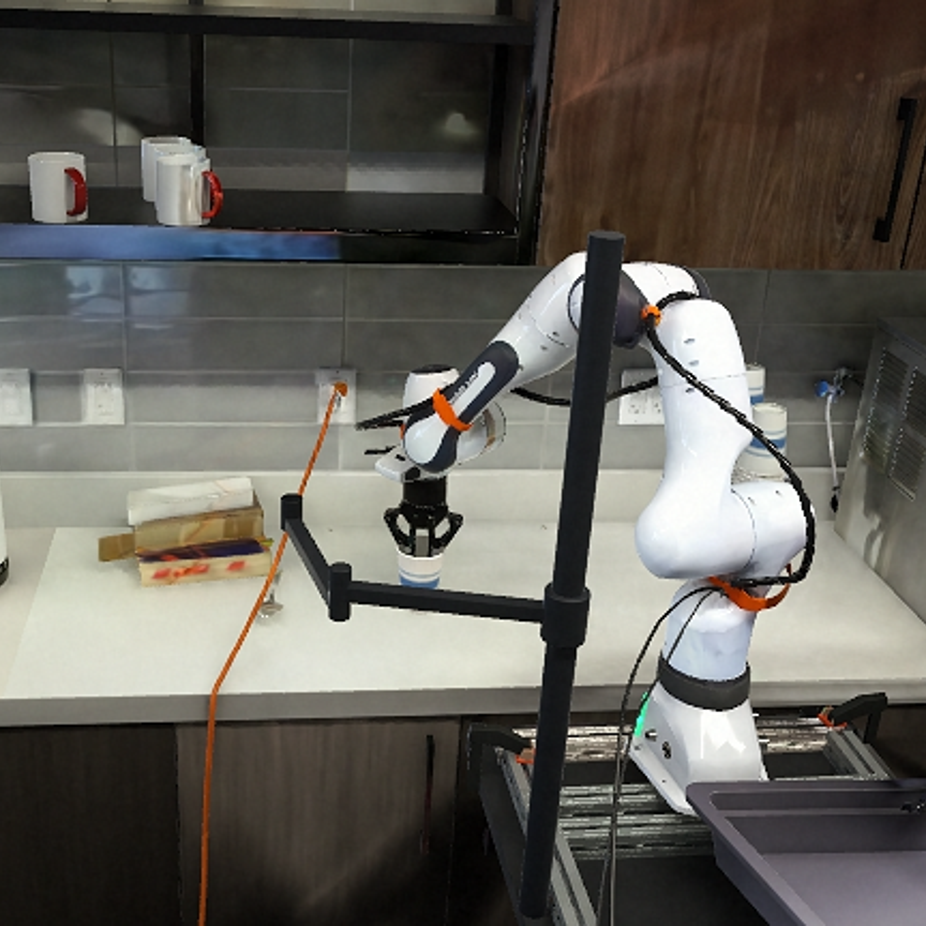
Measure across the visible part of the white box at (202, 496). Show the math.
True span ≈ 22.9 cm
Edge pixels: (128, 509), (250, 488)
Span in the image = sqrt((250 - 128)^2 + (509 - 488)^2) = 124 px
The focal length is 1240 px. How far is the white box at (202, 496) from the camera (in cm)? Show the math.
Depth = focal length * true span / span in the image = 1240 * 22.9 / 124 = 229.0 cm
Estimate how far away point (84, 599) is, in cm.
214.9
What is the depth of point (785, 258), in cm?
198.1
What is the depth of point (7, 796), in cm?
194.4
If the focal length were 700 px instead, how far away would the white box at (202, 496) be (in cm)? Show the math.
Depth = focal length * true span / span in the image = 700 * 22.9 / 124 = 129.3 cm
